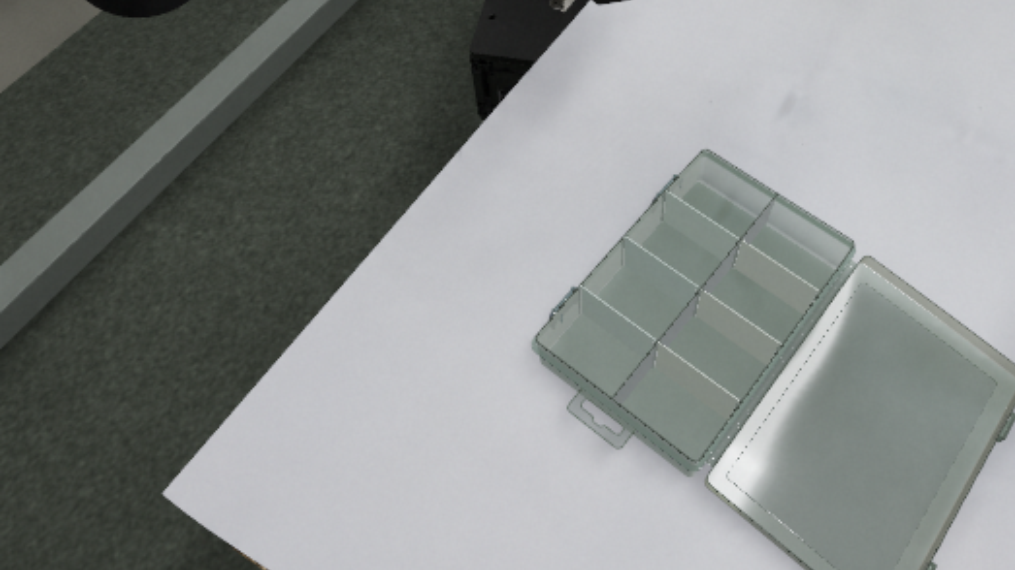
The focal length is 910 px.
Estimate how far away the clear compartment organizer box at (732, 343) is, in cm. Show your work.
Real span ≈ 27.7 cm
Edges: (605, 255), (962, 502)
Span in pixels = √((962 − 605)² + (502 − 255)²) = 434 px
Depth = focal length × real span / span in pixels = 910 × 27.7 / 434 = 58.1 cm
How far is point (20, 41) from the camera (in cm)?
158.3
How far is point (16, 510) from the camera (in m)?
1.155
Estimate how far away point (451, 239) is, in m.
0.661
